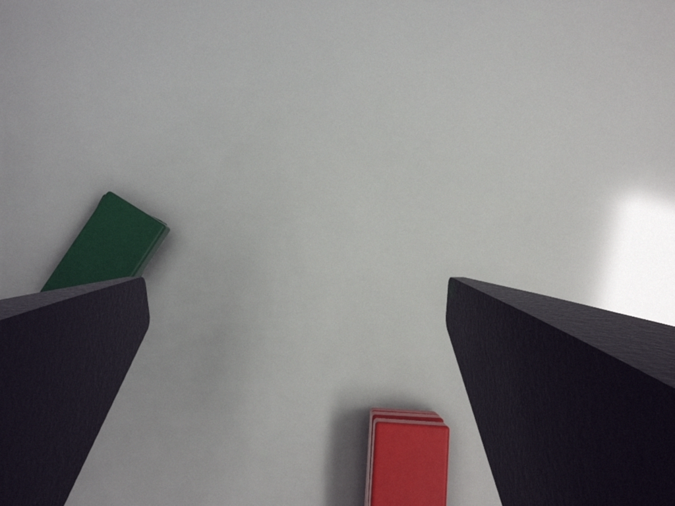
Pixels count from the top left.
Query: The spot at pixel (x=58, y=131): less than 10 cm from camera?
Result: No
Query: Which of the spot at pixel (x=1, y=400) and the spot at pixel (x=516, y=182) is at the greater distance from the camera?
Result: spot at pixel (x=516, y=182)
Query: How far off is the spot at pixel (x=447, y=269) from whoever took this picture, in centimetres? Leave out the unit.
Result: 18.9
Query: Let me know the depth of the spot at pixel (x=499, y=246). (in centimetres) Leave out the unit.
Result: 19.0
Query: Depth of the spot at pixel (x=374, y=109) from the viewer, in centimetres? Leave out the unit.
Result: 19.4
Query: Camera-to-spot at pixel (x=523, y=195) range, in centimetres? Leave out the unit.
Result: 19.2
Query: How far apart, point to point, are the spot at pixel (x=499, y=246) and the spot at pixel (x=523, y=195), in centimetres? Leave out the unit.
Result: 1.9
